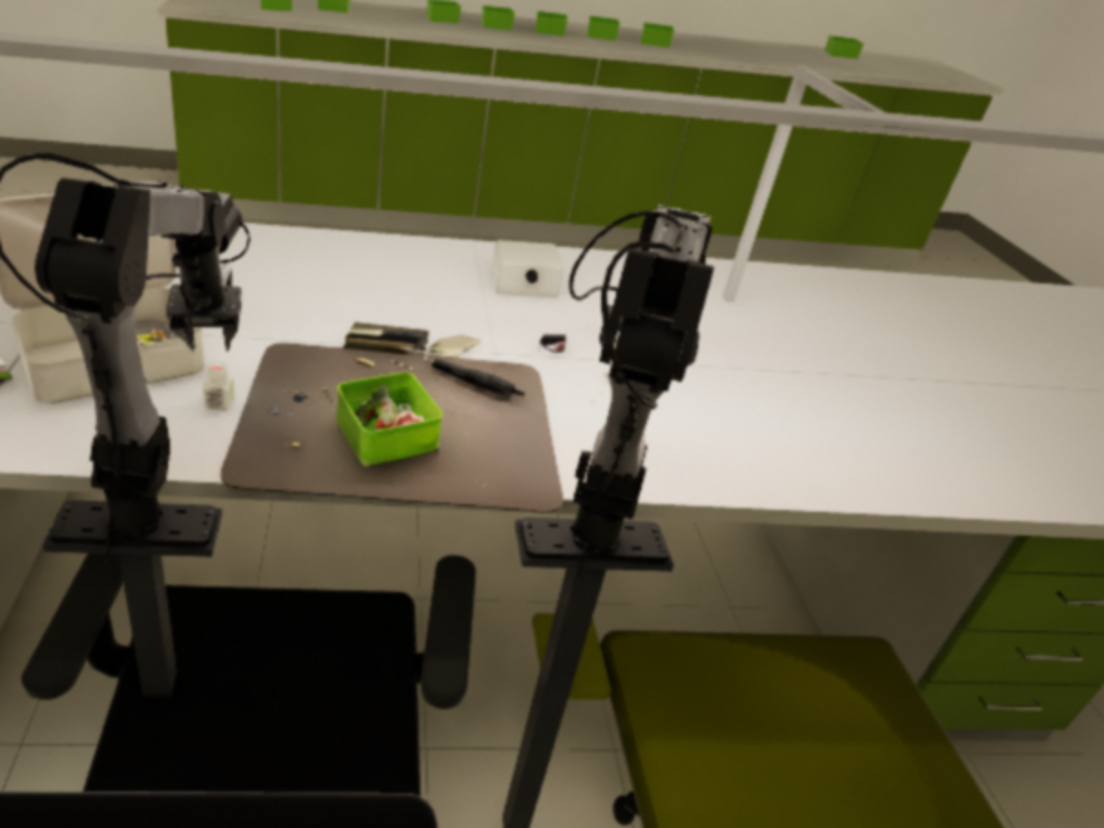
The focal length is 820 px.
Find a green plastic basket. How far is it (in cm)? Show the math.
Pixel: (401, 384)
Edge pixels: (340, 427), (439, 409)
Apparent size = √((439 - 340)² + (427 - 409)²) = 101 px
Actual size ≈ 16.1 cm
Depth = focal length · actual size / apparent size = 820 · 16.1 / 101 = 130.7 cm
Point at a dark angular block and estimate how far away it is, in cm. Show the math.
Pixel: (404, 346)
Edge pixels: (345, 335), (425, 343)
Apparent size = √((425 - 345)² + (343 - 335)²) = 80 px
Actual size ≈ 15.1 cm
Depth = focal length · actual size / apparent size = 820 · 15.1 / 80 = 154.8 cm
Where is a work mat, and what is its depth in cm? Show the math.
Pixel: (507, 468)
Edge pixels: (241, 414), (551, 438)
Apparent size = √((551 - 241)² + (438 - 414)²) = 311 px
Actual size ≈ 50.9 cm
Depth = focal length · actual size / apparent size = 820 · 50.9 / 311 = 134.2 cm
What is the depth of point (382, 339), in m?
1.520
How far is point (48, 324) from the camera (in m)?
1.418
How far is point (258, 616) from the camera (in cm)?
140.8
